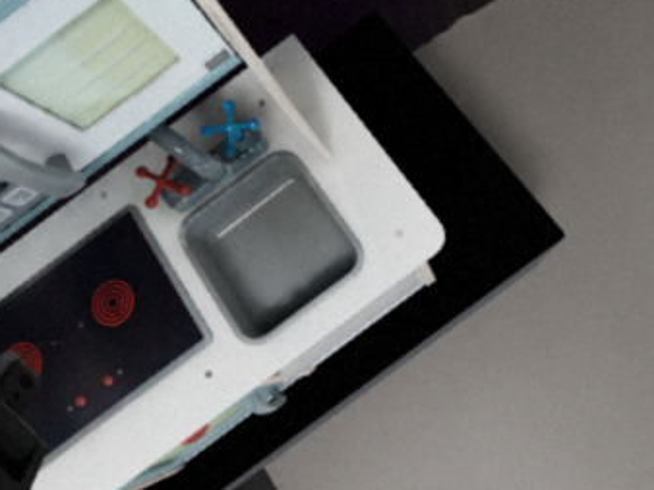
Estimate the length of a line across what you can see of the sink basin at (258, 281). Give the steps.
Actual size ≈ 16.2 cm
Edges: (209, 291), (330, 202)
Apparent size = √((330 − 209)² + (291 − 202)²) = 150 px
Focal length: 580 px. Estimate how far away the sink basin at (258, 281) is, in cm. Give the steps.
Depth = focal length × actual size / apparent size = 580 × 16.2 / 150 = 62.6 cm
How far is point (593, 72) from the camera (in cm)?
141.9
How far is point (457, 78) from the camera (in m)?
1.479
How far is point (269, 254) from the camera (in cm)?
68.3
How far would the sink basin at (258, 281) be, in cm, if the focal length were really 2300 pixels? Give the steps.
Depth = focal length × actual size / apparent size = 2300 × 16.2 / 150 = 248.4 cm
